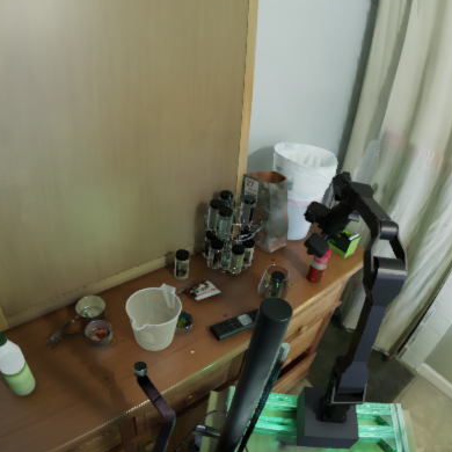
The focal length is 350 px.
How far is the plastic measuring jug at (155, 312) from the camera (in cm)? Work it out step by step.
Physical span: about 15.7 cm
Opposite edges: (147, 288), (166, 347)
Span in the image = sqrt((166 - 147)^2 + (347 - 288)^2) = 62 px
Distance = focal length * physical span / span in the image = 350 * 15.7 / 62 = 88.6 cm
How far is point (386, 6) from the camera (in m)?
1.212
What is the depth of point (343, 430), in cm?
71.4
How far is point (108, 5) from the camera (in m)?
0.653
